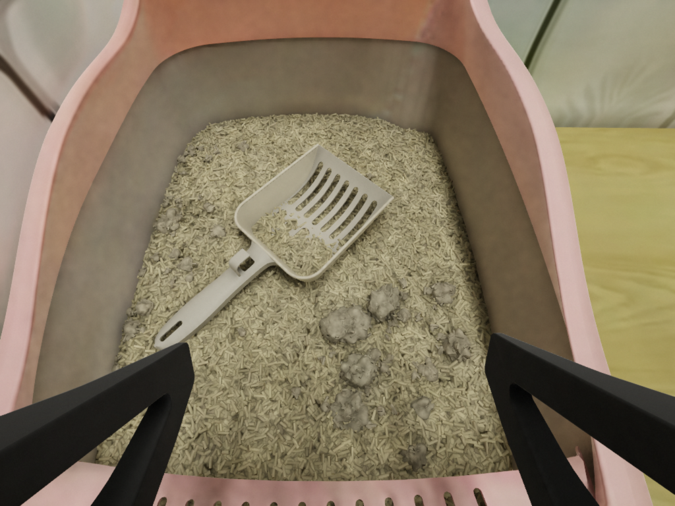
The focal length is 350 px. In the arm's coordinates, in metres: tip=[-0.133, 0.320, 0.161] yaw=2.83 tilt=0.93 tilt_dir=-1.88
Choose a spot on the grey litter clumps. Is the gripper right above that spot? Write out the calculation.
Grey litter clumps: pixel (333, 327)
Spot straight below the gripper: (338, 413)
Error right in the image ≈ -0.003 m
Error up in the image ≈ 0.059 m
Image right, in the arm's axes = (cos(yaw), sin(yaw)) = (cos(2.83), sin(2.83)) = (-0.952, 0.307)
Image up, in the arm's axes = (-sin(yaw), cos(yaw)) = (-0.307, -0.952)
Move = error right × image right + error up × image up = -0.003 × (-0.952, 0.307) + 0.059 × (-0.307, -0.952) = (-0.015, -0.057) m
Target = tip + move = (-0.133, 0.320) + (-0.015, -0.057) = (-0.148, 0.263) m
Distance to move = √((-0.015)² + (-0.057)²) = 0.059 m
Lined up (within 0.02 m)? 0.059 ≥ 0.02, so no
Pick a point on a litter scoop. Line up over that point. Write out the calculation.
Litter scoop: pixel (224, 285)
Spot straight below the gripper: (338, 413)
Error right in the image ≈ -0.090 m
Error up in the image ≈ 0.092 m
Image right, in the arm's axes = (cos(yaw), sin(yaw)) = (cos(2.83), sin(2.83)) = (-0.952, 0.307)
Image up, in the arm's axes = (-sin(yaw), cos(yaw)) = (-0.307, -0.952)
Move = error right × image right + error up × image up = -0.090 × (-0.952, 0.307) + 0.092 × (-0.307, -0.952) = (0.057, -0.115) m
Target = tip + move = (-0.133, 0.320) + (0.057, -0.115) = (-0.076, 0.205) m
Distance to move = √(0.057² + (-0.115)²) = 0.128 m
Lined up before the move (within 0.02 m)? 0.128 ≥ 0.02, so no
